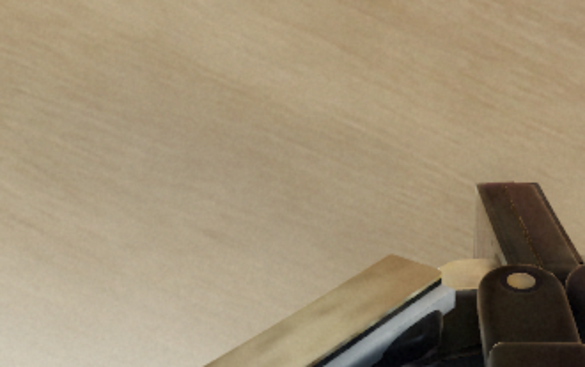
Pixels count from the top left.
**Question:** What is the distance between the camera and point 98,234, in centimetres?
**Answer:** 21.1 cm

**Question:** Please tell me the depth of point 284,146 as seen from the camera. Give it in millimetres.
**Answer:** 200 mm

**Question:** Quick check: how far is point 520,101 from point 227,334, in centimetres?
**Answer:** 9.4 cm

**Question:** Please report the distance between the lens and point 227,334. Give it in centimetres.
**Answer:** 22.2 cm

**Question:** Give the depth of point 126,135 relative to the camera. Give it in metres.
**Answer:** 0.200 m

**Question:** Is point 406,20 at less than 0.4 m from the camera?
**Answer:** Yes

